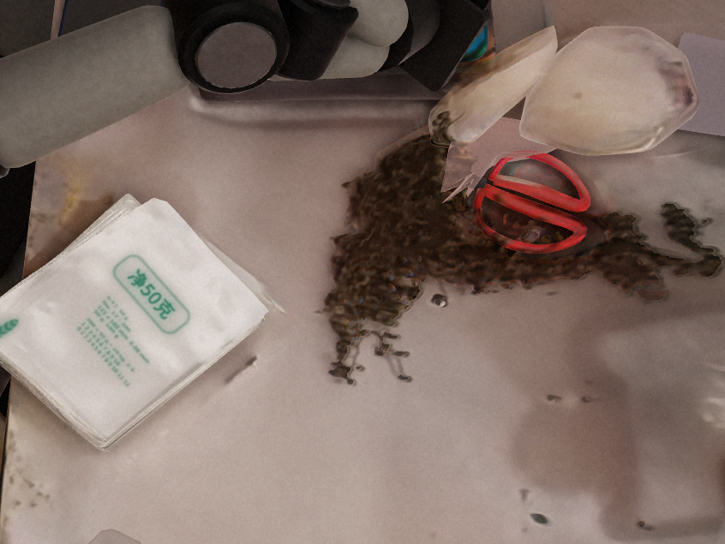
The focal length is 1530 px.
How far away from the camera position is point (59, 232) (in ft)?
3.763

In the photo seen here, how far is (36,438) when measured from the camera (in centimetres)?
109.3

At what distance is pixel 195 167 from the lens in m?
1.178

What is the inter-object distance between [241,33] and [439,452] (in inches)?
15.87

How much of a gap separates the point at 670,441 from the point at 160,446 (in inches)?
14.89

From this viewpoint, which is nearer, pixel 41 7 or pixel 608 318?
pixel 608 318

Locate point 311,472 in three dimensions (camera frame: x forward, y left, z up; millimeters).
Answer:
(1108, 37, -145)

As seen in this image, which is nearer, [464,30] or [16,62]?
[16,62]

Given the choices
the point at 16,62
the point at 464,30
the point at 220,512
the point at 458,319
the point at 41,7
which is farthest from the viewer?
the point at 41,7

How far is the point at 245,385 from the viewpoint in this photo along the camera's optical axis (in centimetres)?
112.4

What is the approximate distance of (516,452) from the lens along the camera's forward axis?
1.131 meters

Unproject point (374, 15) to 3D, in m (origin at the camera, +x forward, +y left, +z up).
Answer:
(0.923, -0.007, 0.154)

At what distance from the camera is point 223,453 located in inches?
43.51

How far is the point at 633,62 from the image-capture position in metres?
1.172

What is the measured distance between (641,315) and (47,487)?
18.22 inches

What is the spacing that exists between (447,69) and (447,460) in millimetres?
296

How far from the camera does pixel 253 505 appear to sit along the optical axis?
1.095m
